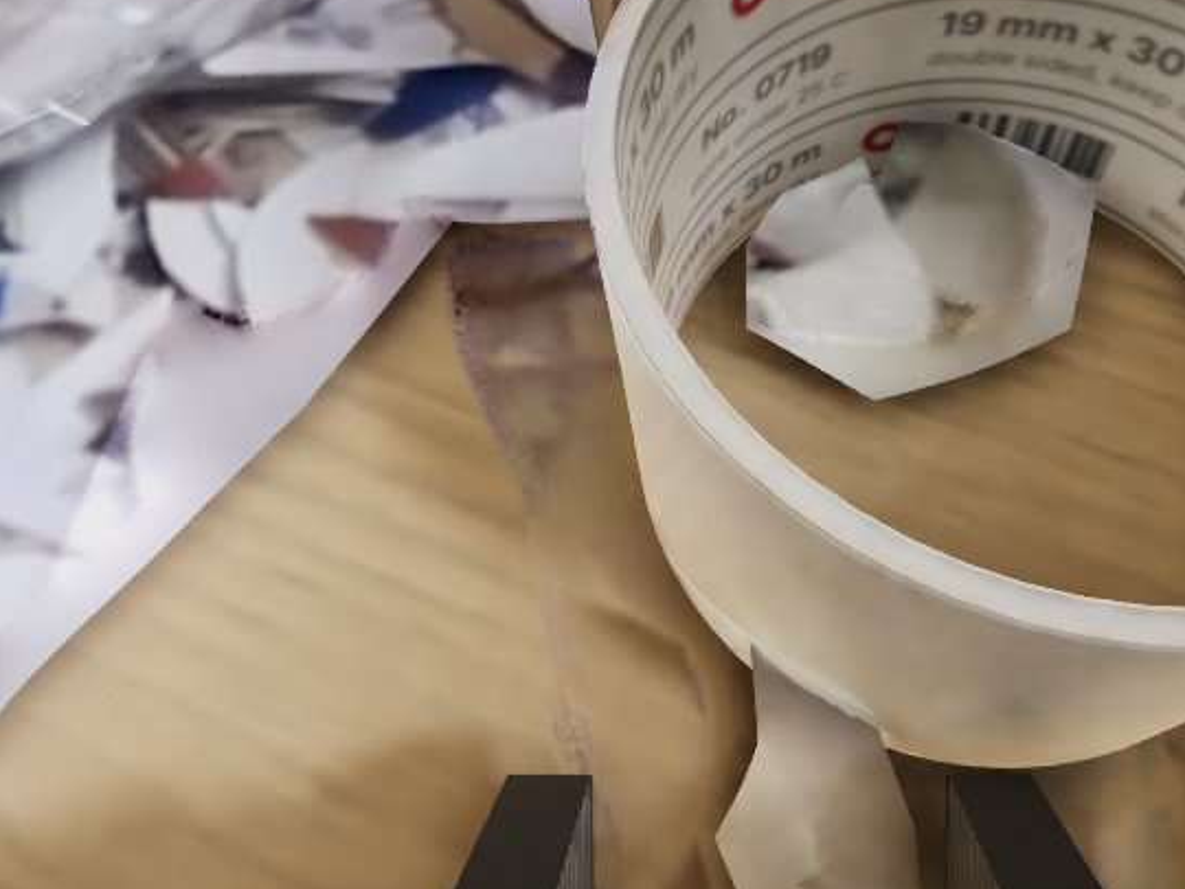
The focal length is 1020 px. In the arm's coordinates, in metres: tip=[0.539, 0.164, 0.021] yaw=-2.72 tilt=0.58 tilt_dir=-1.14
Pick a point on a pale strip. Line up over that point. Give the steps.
Pale strip: at (821, 786)
Going straight down, the gripper lands at: (766, 880)
Error right in the image: about 0.006 m
Error up in the image: about 0.007 m
Image right, in the arm's axes = (cos(yaw), sin(yaw)) = (cos(-2.72), sin(-2.72)) = (-0.912, -0.409)
Image up, in the arm's axes = (-sin(yaw), cos(yaw)) = (0.409, -0.912)
Move = error right * image right + error up * image up = 0.006 * (-0.912, -0.409) + 0.007 * (0.409, -0.912) = (-0.003, -0.009) m
Goal = tip + move = (0.539, 0.164) + (-0.003, -0.009) = (0.536, 0.155) m
Distance to move = sqrt((-0.003)^2 + (-0.009)^2) = 0.009 m
Already lined up (within 0.02 m)? 0.009 < 0.02, so yes
